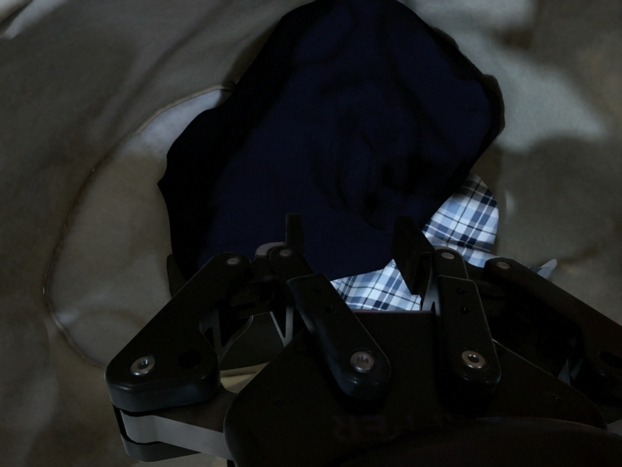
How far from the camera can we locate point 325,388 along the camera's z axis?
76 mm

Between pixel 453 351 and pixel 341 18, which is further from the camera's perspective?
pixel 341 18

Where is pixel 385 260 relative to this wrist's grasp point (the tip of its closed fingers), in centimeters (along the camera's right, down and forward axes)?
(4.1, 2.3, 9.6)

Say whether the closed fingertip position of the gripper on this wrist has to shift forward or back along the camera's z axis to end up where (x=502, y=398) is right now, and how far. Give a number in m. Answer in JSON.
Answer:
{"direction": "back", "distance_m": 0.098}

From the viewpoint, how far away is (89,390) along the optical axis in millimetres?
375

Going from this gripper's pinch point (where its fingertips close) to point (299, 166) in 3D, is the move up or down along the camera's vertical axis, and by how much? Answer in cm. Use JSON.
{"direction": "up", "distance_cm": 4.9}

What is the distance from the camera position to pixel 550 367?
0.354ft

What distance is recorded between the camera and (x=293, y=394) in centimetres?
7.4

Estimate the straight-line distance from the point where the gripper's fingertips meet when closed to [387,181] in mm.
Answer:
104

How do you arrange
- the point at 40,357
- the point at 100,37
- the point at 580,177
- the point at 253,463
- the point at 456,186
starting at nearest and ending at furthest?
the point at 253,463, the point at 100,37, the point at 580,177, the point at 456,186, the point at 40,357

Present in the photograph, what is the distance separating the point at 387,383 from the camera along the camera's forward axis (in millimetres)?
74

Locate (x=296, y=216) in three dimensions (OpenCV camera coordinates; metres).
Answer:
(-0.007, -0.008, 0.161)

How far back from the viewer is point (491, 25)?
8.37 inches

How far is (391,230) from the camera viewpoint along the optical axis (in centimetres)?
26.2

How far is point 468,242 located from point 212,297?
0.227 m

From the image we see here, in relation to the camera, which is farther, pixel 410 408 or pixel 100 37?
pixel 100 37

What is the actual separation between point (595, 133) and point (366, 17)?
0.476 ft

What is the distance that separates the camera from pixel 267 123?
10.75 inches

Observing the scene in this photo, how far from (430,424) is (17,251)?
31.0 centimetres

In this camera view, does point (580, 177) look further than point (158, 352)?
Yes

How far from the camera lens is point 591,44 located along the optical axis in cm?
17.6

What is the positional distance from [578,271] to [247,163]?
0.252m

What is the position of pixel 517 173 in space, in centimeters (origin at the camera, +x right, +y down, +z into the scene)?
(15.9, -4.6, 26.5)

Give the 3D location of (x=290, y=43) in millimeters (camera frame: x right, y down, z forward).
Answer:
(-14, -129, 233)

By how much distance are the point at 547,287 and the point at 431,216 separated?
0.161 m

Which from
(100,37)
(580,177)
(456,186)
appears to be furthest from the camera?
(456,186)

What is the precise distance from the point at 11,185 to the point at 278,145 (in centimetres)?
17.5
